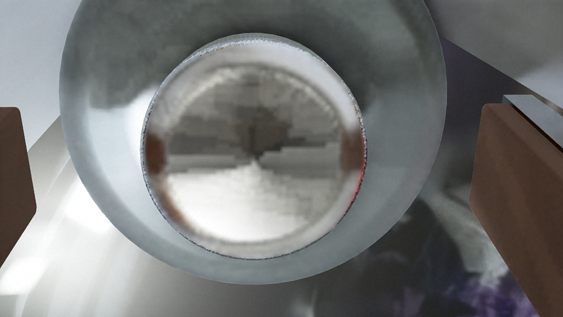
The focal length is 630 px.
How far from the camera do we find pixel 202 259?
0.118 metres

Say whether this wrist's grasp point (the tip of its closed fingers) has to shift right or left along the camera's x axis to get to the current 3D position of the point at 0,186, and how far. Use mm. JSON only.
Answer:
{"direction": "left", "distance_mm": 29}

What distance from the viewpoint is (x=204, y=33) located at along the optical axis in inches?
4.14

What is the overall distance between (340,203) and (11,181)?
0.040m

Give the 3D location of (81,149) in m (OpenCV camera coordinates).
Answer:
(-0.036, -0.002, 0.112)

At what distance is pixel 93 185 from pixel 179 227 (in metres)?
0.040

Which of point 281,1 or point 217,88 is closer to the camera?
point 217,88

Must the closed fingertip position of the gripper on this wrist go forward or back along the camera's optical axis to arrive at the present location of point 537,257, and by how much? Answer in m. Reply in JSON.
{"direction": "back", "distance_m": 0.018}

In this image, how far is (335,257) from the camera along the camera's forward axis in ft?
0.393

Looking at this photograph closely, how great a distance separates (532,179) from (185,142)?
0.130 feet

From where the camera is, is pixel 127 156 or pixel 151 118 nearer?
pixel 151 118

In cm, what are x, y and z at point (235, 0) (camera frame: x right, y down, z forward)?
(-0.8, -2.6, 10.4)

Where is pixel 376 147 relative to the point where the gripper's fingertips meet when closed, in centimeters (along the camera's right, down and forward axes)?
(2.0, -0.2, 2.9)

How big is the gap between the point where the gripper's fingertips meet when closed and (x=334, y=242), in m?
0.040

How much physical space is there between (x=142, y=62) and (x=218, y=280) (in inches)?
1.74

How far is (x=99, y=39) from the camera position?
0.107 metres

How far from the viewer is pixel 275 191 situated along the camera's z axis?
0.258ft

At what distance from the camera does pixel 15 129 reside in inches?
3.04

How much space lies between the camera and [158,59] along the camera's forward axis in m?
0.106

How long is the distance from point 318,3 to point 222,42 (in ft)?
0.107

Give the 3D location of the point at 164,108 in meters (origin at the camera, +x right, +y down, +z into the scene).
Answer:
(-0.014, -0.006, 0.077)

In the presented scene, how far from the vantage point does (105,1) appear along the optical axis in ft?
0.347

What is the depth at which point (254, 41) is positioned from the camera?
76mm
